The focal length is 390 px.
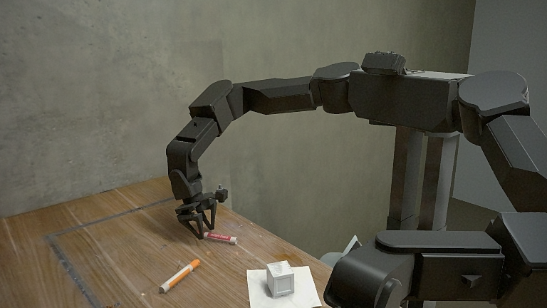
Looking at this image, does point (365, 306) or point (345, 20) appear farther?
point (345, 20)

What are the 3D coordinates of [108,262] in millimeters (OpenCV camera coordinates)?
(-412, 271, 981)

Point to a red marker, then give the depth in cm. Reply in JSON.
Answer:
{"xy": [233, 241], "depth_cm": 104.8}

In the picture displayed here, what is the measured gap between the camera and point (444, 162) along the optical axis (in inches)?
39.15

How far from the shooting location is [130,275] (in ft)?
3.05

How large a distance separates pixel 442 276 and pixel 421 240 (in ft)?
0.16

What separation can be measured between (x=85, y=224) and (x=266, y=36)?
106.4cm

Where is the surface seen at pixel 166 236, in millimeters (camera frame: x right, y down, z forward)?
(-301, 231, 1102)

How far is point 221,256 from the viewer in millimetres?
1002

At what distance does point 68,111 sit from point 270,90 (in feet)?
2.24

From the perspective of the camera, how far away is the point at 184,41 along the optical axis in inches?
58.75

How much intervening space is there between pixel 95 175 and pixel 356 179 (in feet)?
5.05

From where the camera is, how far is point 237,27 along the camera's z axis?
163.3 cm

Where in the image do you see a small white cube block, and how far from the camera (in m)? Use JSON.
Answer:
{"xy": [282, 277], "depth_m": 0.834}

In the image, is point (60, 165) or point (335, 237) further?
point (335, 237)

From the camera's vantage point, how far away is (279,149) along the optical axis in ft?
6.36

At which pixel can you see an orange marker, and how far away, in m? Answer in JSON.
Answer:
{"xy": [162, 286], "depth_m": 0.857}

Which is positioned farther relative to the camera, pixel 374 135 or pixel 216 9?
pixel 374 135

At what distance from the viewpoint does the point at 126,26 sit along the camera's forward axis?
1344 mm

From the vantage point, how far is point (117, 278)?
91.8 cm
